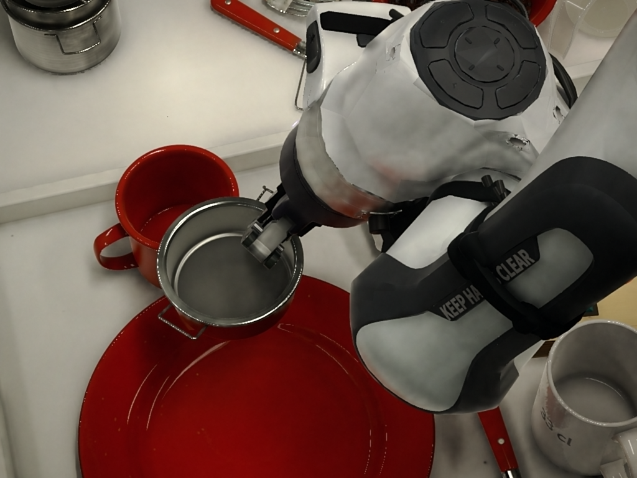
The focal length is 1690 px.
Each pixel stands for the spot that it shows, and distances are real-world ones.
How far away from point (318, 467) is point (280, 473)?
0.028 metres

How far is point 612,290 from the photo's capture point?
74.8 cm

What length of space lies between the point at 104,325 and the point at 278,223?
272 mm

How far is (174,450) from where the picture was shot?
1.236 metres

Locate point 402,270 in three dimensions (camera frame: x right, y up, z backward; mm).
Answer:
(43, -16, -860)

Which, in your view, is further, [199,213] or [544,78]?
[199,213]

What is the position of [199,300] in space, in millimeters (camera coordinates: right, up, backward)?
(-82, -42, -1170)

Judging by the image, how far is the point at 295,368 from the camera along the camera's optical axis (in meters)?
1.267

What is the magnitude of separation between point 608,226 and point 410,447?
0.530m

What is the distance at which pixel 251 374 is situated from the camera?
126.4 cm

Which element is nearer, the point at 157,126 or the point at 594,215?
the point at 594,215

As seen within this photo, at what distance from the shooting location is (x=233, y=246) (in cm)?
119.1

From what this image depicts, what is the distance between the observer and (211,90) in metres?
1.396

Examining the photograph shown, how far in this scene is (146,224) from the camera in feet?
4.357

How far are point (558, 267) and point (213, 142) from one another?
65.5 centimetres

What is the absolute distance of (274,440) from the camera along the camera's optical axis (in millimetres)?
1238

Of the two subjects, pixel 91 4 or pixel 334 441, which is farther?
pixel 91 4
